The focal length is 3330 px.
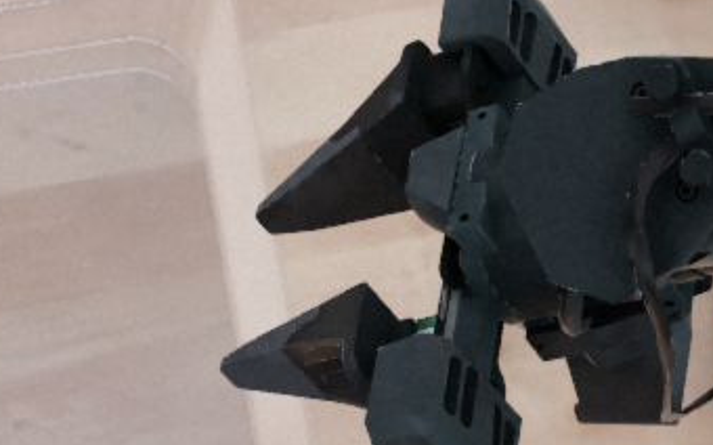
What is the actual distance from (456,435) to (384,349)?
33 millimetres

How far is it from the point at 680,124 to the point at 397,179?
0.202 metres

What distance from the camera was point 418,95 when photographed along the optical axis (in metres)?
1.021

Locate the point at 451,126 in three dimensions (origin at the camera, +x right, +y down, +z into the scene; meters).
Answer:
(0.029, -0.029, 1.023)

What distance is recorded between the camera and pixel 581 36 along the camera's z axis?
1340 mm

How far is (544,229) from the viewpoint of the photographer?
877 mm

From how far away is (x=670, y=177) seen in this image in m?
0.858

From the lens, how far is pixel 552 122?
87.4cm

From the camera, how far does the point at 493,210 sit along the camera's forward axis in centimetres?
96.6

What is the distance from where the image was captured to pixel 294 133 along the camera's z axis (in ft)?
4.335

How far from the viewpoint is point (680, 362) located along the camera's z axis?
1.030m

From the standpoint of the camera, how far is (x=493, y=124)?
983 millimetres

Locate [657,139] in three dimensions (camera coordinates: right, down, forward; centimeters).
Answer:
(7.8, -2.1, 86.0)

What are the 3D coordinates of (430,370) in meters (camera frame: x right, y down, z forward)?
(0.021, 0.042, 0.939)
